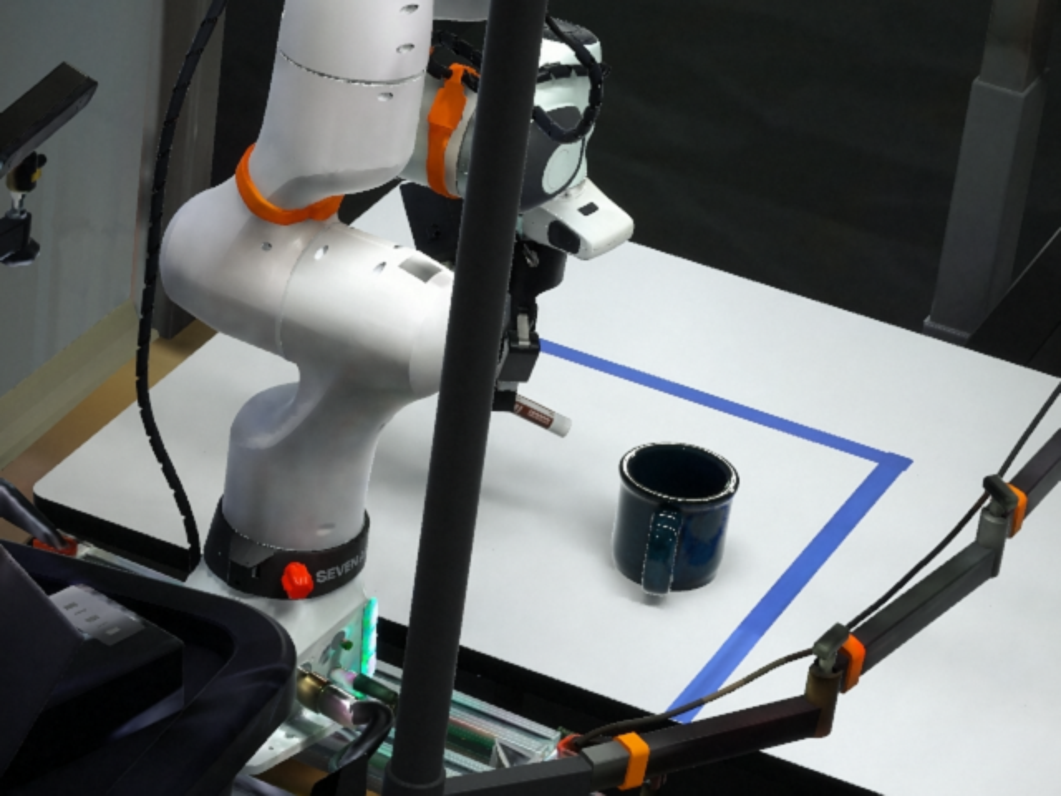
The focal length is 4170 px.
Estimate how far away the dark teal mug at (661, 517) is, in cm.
358.0
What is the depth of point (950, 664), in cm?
354.3
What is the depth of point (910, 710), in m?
3.474
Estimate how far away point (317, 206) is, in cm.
305.7
